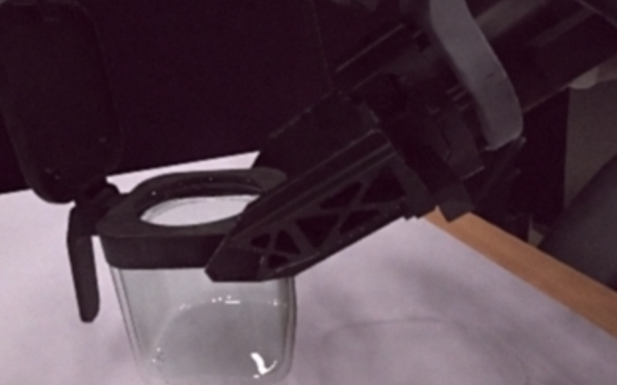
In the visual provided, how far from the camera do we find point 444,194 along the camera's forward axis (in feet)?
0.429

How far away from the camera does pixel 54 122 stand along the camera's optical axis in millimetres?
172

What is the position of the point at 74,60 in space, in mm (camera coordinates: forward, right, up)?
(190, -102, 57)

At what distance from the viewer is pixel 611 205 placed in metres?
0.362

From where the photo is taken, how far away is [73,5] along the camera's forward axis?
0.608 feet

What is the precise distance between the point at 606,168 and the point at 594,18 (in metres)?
0.301

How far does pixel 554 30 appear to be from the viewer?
0.451 ft

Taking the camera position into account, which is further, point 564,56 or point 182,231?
point 182,231

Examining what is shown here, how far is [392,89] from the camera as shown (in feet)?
0.516

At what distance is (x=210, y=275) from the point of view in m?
0.154

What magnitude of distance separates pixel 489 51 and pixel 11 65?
15.9cm

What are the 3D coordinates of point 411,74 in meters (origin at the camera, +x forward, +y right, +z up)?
(0.152, 0.033, 0.039)

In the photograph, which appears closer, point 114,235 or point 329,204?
point 329,204

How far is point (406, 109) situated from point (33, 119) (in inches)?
5.29

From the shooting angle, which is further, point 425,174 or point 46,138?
point 46,138

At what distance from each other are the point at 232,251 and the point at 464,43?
10.0 cm

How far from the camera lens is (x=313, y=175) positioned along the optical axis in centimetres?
13.7
